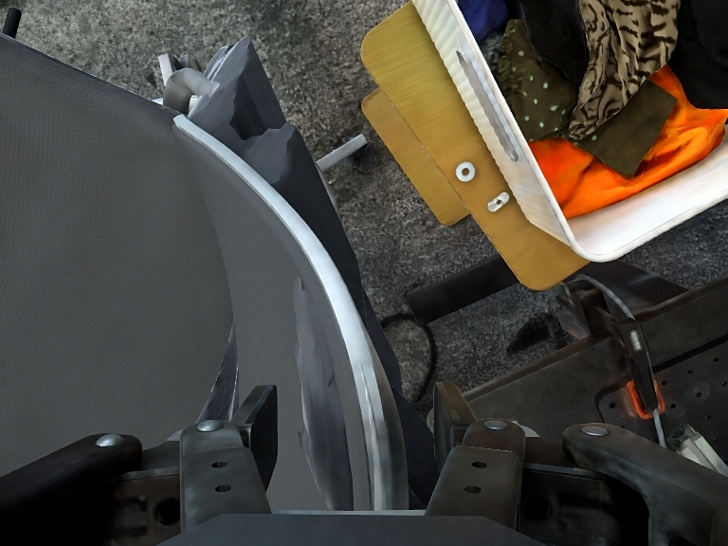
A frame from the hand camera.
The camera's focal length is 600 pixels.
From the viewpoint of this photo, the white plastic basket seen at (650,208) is 49 centimeters away.
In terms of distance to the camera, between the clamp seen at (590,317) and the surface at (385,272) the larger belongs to the surface at (385,272).
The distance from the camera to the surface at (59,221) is 54 centimeters.
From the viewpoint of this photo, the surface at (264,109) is 31 centimeters away.
